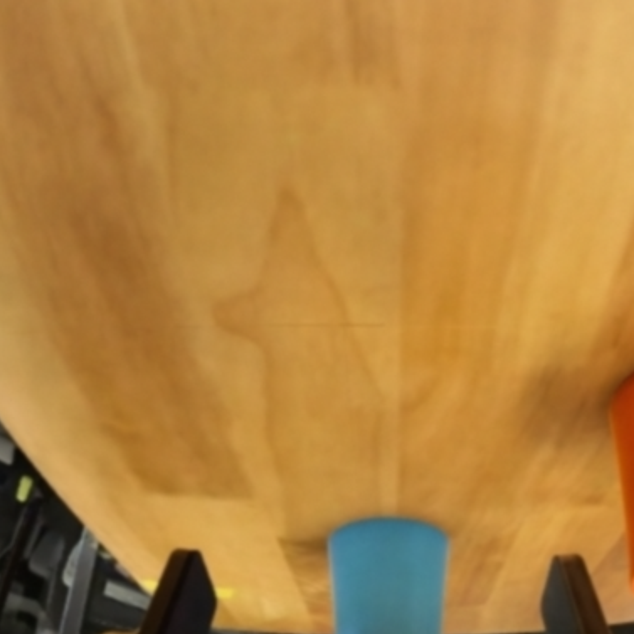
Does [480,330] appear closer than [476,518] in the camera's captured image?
Yes

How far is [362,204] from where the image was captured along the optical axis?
0.164m

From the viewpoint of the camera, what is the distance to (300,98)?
0.144 meters

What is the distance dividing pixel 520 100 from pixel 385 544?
0.773 ft

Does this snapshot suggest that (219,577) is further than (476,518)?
Yes

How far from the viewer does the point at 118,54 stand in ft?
0.454

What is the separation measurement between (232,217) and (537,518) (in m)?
0.242

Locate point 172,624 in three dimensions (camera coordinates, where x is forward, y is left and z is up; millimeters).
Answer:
(97, 33, -64)

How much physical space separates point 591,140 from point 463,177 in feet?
0.135

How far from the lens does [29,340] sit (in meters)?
0.220

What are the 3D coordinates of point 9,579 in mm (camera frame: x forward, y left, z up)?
(533, 402, -305)

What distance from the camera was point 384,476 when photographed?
259 millimetres

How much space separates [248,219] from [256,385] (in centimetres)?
8.0

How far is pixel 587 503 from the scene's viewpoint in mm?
262

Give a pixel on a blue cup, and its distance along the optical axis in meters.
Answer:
[411, 592], 0.254 meters

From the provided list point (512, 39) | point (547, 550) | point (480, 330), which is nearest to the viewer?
point (512, 39)

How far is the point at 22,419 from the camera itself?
261 millimetres

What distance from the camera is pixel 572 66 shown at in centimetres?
12.5
